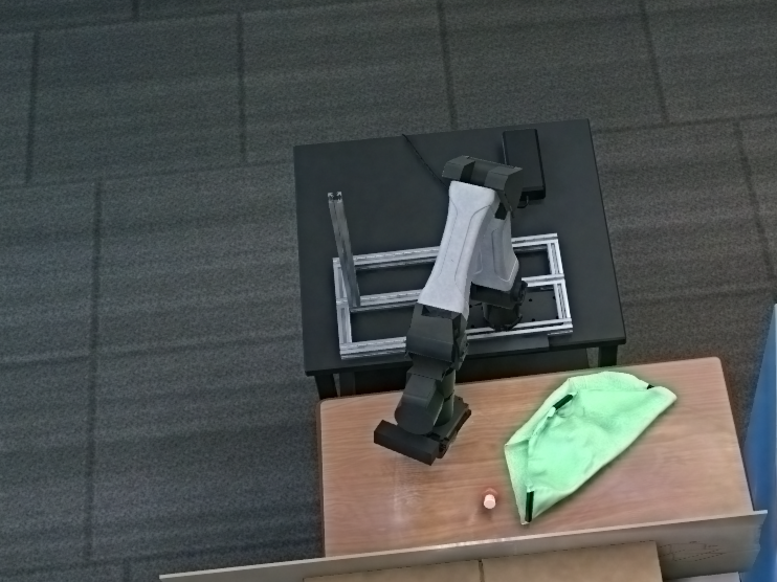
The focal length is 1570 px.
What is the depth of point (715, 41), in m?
3.859
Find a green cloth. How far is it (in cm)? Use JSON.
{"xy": [627, 406], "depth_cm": 244.0}
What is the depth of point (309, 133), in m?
3.722
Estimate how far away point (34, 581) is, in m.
3.145
